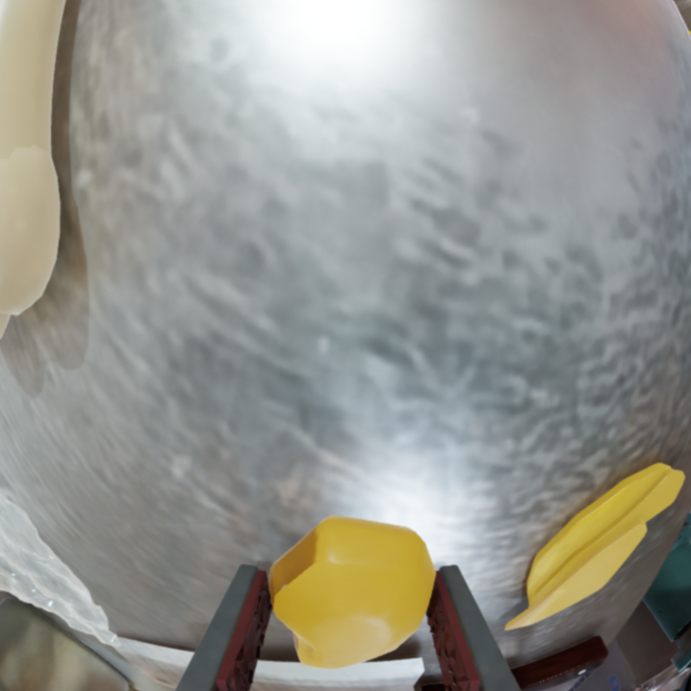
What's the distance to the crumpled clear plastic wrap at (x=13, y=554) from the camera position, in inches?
3.5 inches.

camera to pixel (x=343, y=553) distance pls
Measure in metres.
0.062 metres.

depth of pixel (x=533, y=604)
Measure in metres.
0.089 metres.

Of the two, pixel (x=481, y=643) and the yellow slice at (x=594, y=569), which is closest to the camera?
Pixel (x=481, y=643).

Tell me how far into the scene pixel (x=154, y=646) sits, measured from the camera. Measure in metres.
0.112 metres.

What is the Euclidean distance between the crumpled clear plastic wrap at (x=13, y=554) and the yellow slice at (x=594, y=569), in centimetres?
24.8 centimetres.

